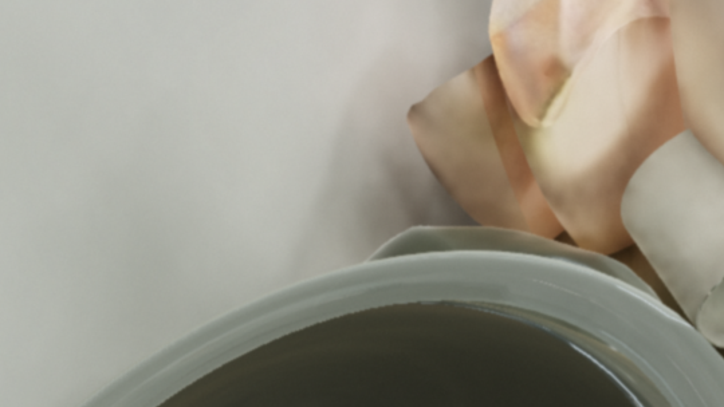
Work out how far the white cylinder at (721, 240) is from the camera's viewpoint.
23.7 centimeters

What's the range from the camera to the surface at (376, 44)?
34.4 centimeters

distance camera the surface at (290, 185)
28.4 centimeters

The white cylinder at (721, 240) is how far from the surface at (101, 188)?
17.5 centimeters

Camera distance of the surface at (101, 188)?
21.1 centimeters

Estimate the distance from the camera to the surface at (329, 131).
30.8 centimeters

